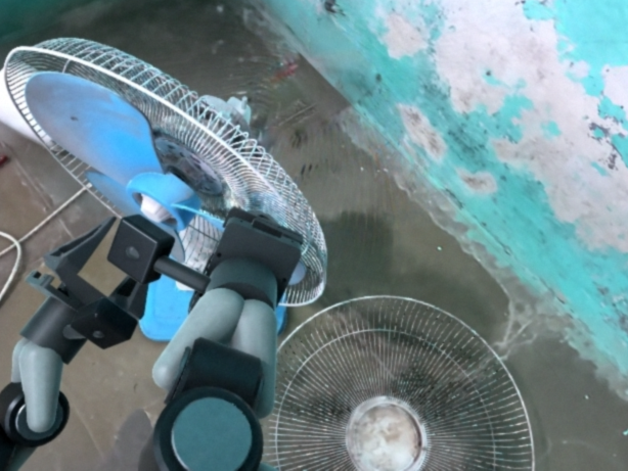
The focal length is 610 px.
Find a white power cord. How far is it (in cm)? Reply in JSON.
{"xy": [10, 279], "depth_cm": 93.9}
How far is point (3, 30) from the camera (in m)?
1.156
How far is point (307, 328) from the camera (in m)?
0.984
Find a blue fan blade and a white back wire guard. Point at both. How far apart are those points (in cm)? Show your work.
Blue fan blade: at (105, 148), depth ≈ 63.8 cm
White back wire guard: at (223, 189), depth ≈ 70.0 cm
Gap in the image plane ≈ 12.0 cm
Depth gap = 70.0 − 63.8 = 6.2 cm
Total distance = √(gap in the image plane² + depth gap²) = √(12.0² + 6.2²) = 13.5 cm
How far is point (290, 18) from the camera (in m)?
1.240
